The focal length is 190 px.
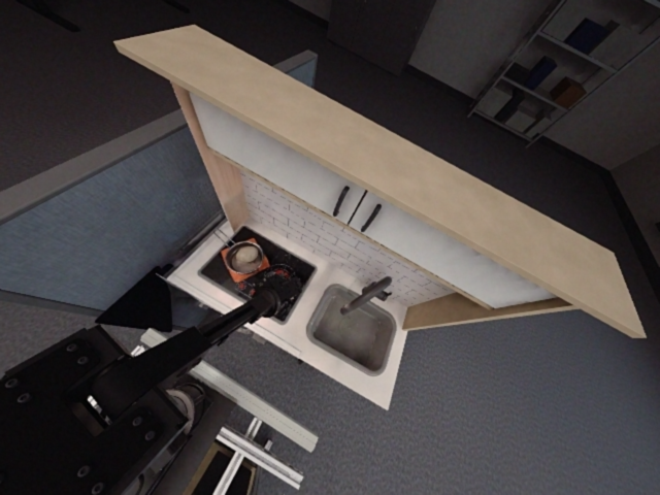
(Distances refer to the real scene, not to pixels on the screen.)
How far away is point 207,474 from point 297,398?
41.2 cm

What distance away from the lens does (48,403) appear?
11.4 cm

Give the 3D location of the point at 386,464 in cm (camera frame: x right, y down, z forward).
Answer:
(27.0, 104.4, 92.6)

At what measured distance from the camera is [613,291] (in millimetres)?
213

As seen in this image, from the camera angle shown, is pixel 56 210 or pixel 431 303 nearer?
pixel 56 210

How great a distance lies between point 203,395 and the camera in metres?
0.390

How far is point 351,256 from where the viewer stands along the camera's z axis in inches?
21.29

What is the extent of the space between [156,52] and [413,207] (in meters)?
0.340

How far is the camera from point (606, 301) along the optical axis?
8.01 inches

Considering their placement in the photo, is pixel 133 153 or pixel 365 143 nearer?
pixel 365 143

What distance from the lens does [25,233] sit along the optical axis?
29.6 cm

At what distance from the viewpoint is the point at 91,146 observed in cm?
132.6

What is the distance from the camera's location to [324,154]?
0.207 metres

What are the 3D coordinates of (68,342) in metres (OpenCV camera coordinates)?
(-0.178, 0.065, 0.131)

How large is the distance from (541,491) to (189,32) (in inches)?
86.14

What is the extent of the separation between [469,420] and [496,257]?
1459 mm

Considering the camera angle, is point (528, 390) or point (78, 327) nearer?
point (78, 327)
